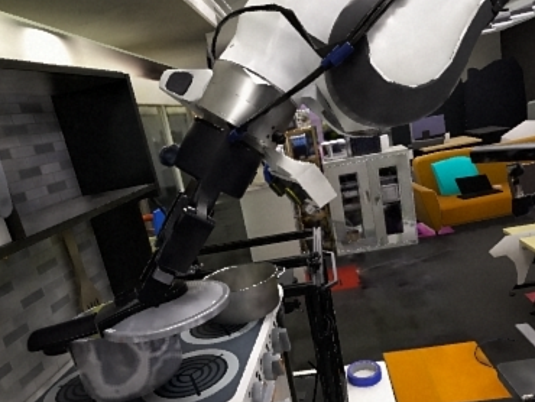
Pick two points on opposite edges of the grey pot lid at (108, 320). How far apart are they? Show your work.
Physical span ≈ 19.1 cm
Endpoints: (29, 337), (231, 296)
Apparent span = √((231 − 29)² + (337 − 296)²) = 206 px
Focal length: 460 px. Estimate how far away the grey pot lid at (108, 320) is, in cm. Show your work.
Distance = focal length × physical span / apparent span = 460 × 19.1 / 206 = 42.7 cm
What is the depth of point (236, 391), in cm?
49.0
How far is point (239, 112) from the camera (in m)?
0.391
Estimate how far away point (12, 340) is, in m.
0.550
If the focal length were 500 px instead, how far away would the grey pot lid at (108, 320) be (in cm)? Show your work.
Distance = focal length × physical span / apparent span = 500 × 19.1 / 206 = 46.4 cm
